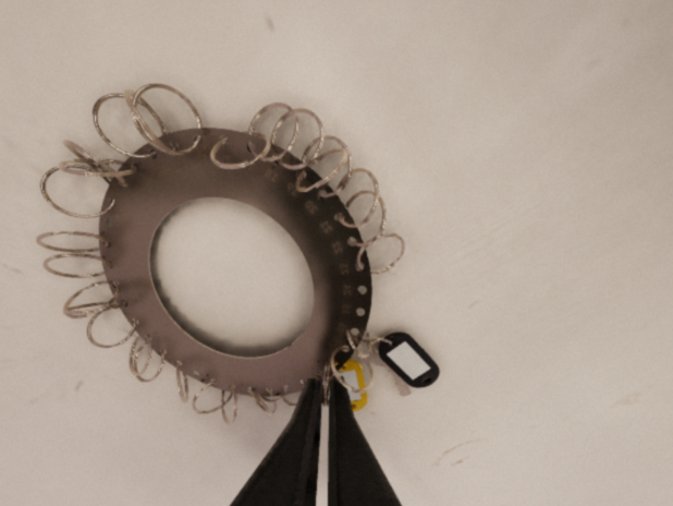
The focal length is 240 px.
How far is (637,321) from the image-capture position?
5.09 inches

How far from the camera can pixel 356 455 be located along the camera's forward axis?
77 mm

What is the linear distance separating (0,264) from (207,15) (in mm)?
169

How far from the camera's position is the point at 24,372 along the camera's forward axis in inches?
6.38

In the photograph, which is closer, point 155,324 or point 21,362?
point 155,324

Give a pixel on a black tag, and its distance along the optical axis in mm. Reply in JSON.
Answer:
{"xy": [414, 366], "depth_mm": 141}

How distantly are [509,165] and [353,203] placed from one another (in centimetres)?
6.9

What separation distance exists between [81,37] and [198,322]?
0.133 meters

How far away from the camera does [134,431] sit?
0.594 ft

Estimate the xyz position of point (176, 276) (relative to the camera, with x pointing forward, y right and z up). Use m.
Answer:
(0.131, -0.086, -0.013)

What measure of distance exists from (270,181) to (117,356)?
0.514 feet

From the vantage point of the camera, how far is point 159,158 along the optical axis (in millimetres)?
104

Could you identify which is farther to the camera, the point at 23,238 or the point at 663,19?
the point at 23,238

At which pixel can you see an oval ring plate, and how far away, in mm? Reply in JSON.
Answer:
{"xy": [329, 314], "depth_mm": 115}

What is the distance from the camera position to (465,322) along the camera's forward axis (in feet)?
0.440

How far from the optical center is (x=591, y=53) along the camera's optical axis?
0.291 ft

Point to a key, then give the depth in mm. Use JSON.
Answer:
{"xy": [405, 387], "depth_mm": 151}

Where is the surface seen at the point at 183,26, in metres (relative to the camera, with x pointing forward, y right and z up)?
(0.091, -0.057, 0.084)

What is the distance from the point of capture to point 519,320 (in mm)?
132
